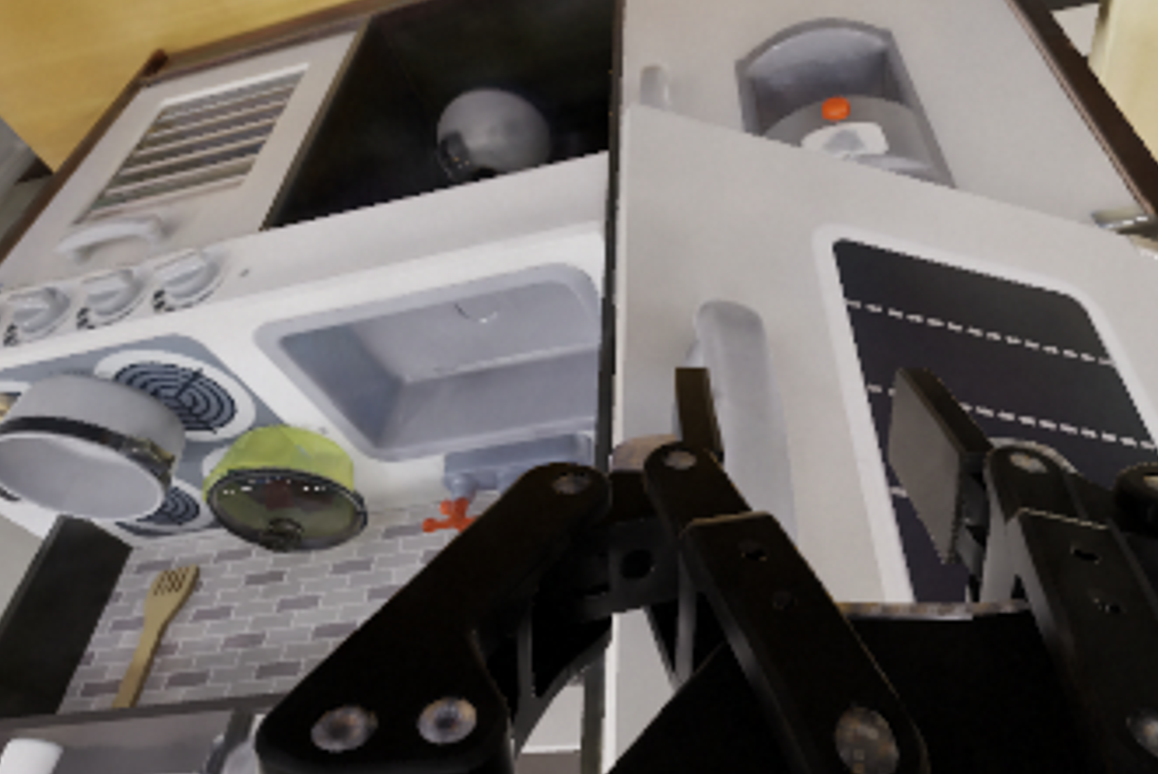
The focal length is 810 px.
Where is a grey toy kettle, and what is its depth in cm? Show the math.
Position in the image: (505, 110)
Edge pixels: (437, 144), (545, 119)
Size in pixels = sqrt((545 - 437)^2 + (144 - 119)^2) = 111 px
Actual size: about 12.6 cm
Depth = focal length * actual size / size in pixels = 810 * 12.6 / 111 = 91.9 cm
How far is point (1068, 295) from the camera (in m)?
0.339
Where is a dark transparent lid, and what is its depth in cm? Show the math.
Position in the image: (316, 523)
Edge pixels: (210, 509), (366, 509)
Size in pixels = 366 - 210 = 156 px
Actual size: about 11.6 cm
Depth = focal length * actual size / size in pixels = 810 * 11.6 / 156 = 60.2 cm
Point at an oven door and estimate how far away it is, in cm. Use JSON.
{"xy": [162, 180], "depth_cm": 78.3}
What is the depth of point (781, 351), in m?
0.265
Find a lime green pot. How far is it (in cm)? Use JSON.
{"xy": [299, 443], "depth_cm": 64.2}
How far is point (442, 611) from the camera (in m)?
0.092
